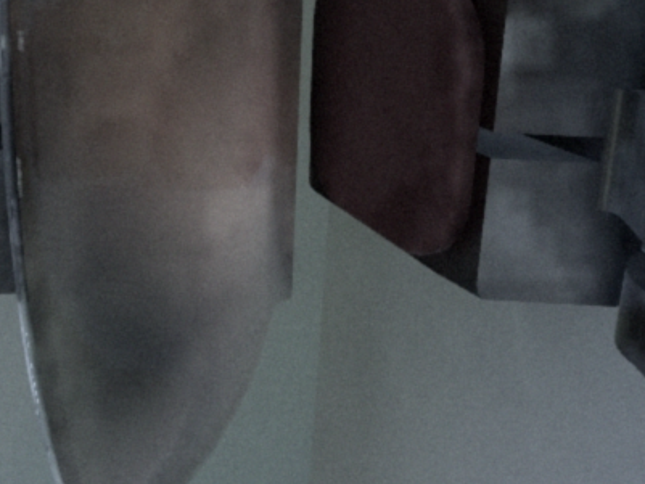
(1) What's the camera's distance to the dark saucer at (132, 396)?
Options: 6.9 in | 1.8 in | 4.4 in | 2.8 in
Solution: 4.4 in
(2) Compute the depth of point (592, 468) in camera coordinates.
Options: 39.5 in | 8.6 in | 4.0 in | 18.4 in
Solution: 8.6 in
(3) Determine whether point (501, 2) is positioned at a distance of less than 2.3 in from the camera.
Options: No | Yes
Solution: No
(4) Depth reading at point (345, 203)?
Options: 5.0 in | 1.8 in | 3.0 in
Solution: 5.0 in
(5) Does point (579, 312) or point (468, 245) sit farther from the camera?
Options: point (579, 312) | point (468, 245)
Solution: point (579, 312)
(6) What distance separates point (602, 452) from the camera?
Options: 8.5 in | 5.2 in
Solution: 8.5 in
